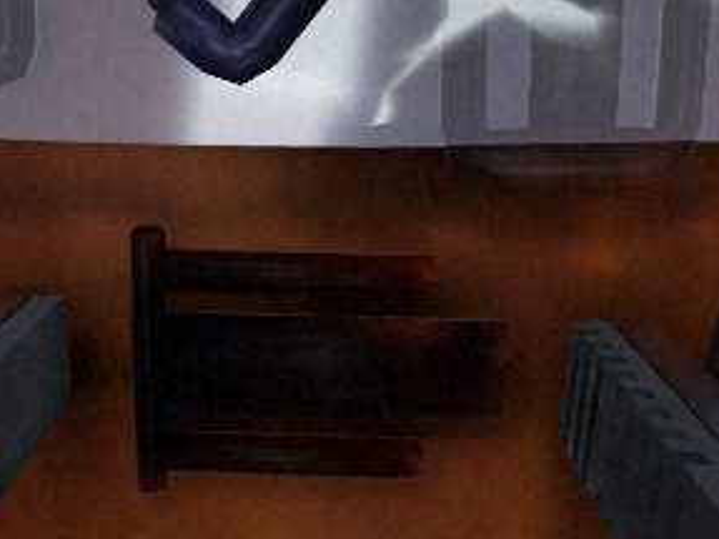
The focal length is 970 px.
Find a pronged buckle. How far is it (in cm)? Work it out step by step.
Location: (211, 349)
Opposite edges: (133, 358), (508, 350)
Size in the image = √((508 − 133)² + (358 − 350)²) = 375 px
True size ≈ 3.8 cm
Depth = focal length × true size / size in the image = 970 × 3.8 / 375 = 9.8 cm
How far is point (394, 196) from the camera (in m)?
0.100
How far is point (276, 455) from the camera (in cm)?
10.1
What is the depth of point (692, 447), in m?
0.066
